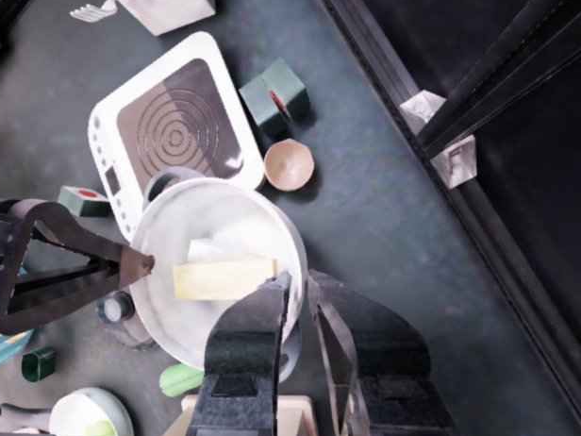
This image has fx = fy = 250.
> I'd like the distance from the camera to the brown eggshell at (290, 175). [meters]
0.246
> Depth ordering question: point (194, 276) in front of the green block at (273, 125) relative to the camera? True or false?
True
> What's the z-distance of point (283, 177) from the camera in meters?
0.245
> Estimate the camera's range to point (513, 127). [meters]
0.153
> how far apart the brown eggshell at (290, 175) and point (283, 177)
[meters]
0.007
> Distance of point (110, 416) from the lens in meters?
0.256
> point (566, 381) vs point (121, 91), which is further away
point (121, 91)
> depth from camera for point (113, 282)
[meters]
0.129
